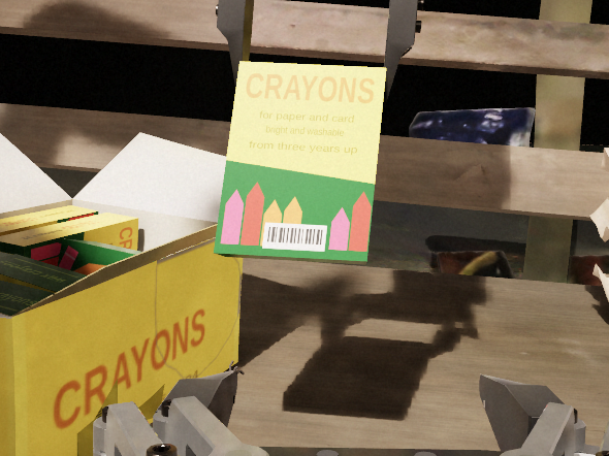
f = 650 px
Query: Verify: pixel (13, 169) has smaller depth from the camera than pixel (108, 303). Answer yes or no.
Result: No.
Query: Depth difference? the crayon pack near (296, 148) vs. pixel (510, 454).
Result: 17.9 cm.
Query: Which is closest to the camera between pixel (65, 249) and pixel (315, 67)?
Result: Pixel (315, 67).
Query: Of pixel (33, 448) and pixel (182, 203), which lies nearer to the camera?
Result: Pixel (33, 448).
Query: what is distance between pixel (182, 203) and the crayon pack near (296, 148)
Result: 18.6 cm.
